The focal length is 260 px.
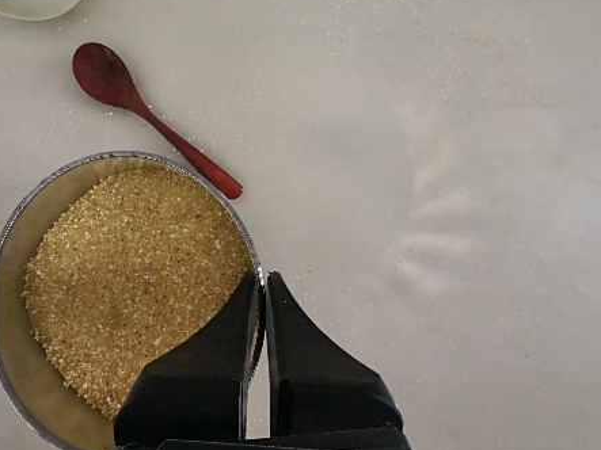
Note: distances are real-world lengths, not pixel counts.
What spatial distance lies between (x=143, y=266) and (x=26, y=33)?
0.866ft

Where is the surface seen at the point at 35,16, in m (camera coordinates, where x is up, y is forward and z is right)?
(0.167, 0.147, -0.213)

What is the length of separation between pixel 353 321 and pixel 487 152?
0.516 feet

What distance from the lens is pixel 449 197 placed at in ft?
0.689

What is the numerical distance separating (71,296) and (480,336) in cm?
26.9

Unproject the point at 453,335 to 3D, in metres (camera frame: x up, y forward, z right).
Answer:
(-0.076, 0.220, 0.102)

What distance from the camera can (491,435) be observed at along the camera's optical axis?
228mm

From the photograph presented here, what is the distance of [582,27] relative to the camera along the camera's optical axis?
20.4 centimetres

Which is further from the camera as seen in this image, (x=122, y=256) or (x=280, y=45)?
(x=280, y=45)

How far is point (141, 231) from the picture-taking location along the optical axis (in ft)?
0.423

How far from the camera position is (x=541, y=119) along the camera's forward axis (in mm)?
209

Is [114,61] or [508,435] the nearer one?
[114,61]

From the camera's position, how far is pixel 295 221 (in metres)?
0.204

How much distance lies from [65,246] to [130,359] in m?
0.072

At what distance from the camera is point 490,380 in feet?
0.737

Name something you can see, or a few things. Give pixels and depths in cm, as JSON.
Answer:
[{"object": "dark red spoon", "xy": [114, 80], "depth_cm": 17.7}]

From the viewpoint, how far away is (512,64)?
204mm

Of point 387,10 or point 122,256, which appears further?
point 387,10
